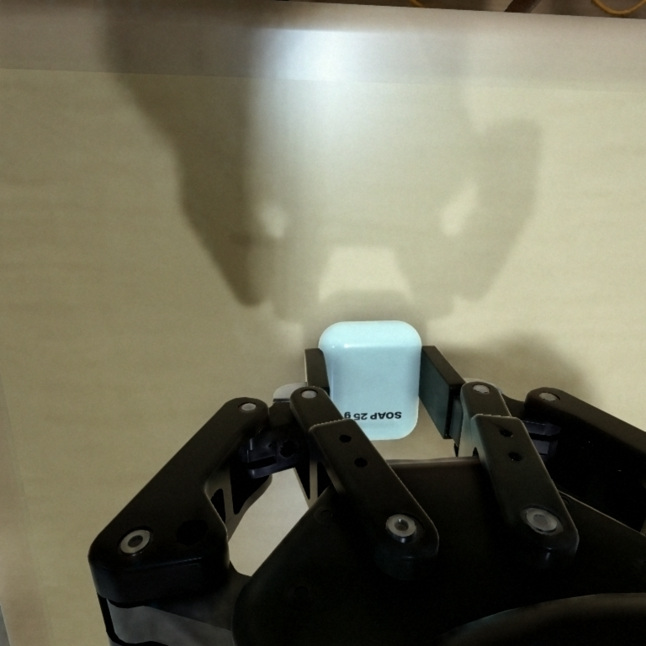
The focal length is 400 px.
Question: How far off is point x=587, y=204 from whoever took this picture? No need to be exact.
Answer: 17 cm

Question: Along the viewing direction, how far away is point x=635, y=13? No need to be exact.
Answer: 85 cm

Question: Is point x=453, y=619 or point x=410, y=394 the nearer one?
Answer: point x=453, y=619

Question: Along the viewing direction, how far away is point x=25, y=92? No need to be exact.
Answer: 14 cm

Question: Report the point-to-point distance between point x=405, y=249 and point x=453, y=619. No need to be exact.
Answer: 13 cm

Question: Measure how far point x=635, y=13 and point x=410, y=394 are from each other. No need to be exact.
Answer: 116 cm

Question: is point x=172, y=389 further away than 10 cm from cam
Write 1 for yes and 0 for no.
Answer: 1

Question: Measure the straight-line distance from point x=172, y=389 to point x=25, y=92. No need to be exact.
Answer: 13 cm

